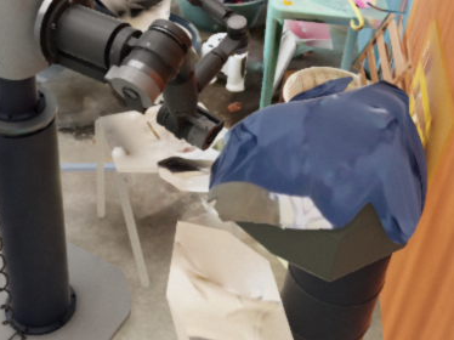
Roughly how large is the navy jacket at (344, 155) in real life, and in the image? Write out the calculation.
Actual size ≈ 52.6 cm
Edge pixels: (224, 141), (425, 166)
Size in pixels = √((425 − 224)² + (166 − 141)²) = 203 px
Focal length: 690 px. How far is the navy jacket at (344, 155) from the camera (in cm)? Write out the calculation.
Distance = focal length × actual size / size in pixels = 690 × 52.6 / 203 = 178.8 cm
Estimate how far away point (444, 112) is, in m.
1.809
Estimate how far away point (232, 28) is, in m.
1.838
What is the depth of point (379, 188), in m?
1.607
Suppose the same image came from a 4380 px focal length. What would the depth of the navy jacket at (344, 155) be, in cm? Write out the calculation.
Distance = focal length × actual size / size in pixels = 4380 × 52.6 / 203 = 1134.9 cm
